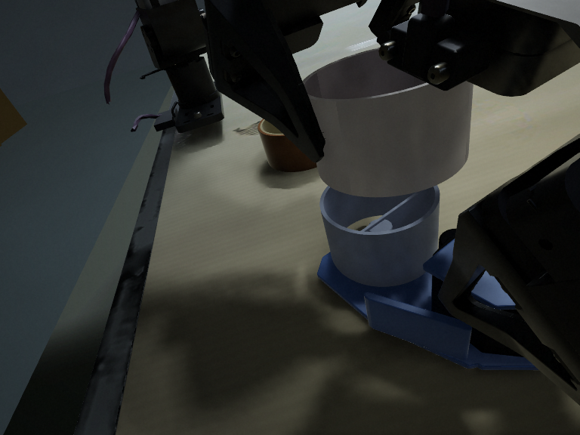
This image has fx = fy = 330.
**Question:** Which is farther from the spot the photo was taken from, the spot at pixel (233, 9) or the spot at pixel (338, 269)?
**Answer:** The spot at pixel (338, 269)

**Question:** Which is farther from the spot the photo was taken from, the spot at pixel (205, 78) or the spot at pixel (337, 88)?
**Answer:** The spot at pixel (205, 78)

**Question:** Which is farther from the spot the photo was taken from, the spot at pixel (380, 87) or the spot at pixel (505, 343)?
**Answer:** The spot at pixel (380, 87)

